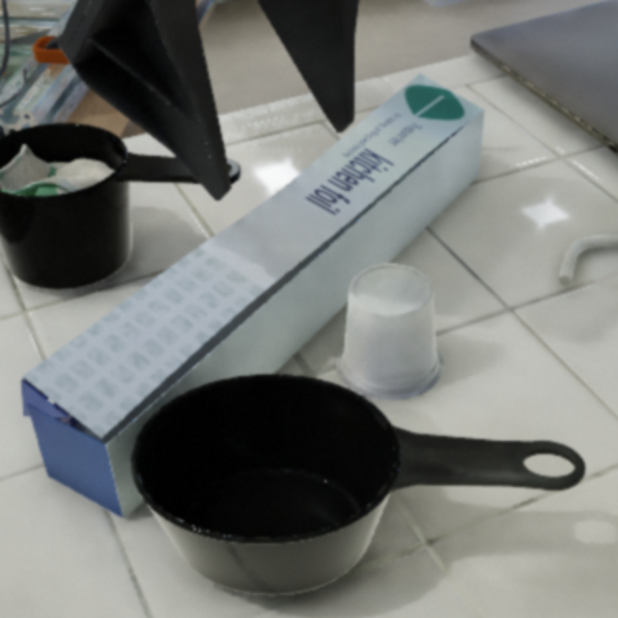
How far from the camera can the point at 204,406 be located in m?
0.416

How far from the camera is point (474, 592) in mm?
386

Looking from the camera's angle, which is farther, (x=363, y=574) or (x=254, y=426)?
(x=254, y=426)

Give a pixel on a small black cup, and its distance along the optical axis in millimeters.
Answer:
(270, 514), 417 millimeters

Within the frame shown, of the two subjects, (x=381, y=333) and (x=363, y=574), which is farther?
(x=381, y=333)

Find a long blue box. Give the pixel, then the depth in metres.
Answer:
(131,371), 0.416 metres

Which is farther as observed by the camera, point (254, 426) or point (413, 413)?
point (413, 413)

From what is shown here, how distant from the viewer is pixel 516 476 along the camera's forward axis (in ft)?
1.224

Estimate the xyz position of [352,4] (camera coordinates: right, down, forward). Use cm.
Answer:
(1.8, -12.7, 43.3)

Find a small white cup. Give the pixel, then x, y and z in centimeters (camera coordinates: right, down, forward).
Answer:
(388, 330), at (3.5, 1.0, 45.2)

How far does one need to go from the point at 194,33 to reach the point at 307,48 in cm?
9.0

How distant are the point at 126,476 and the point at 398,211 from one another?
0.216 m

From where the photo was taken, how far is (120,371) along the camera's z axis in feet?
1.359

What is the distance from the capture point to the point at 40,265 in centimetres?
52.9

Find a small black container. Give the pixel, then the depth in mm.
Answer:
(82,227), 518 mm

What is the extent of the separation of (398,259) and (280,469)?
0.168 metres

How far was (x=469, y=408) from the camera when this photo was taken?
465 millimetres

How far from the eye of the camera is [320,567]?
372mm

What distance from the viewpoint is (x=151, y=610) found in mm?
386

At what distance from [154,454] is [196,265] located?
0.328 ft

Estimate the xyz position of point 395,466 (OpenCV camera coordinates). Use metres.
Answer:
(0.032, 0.058, 0.375)
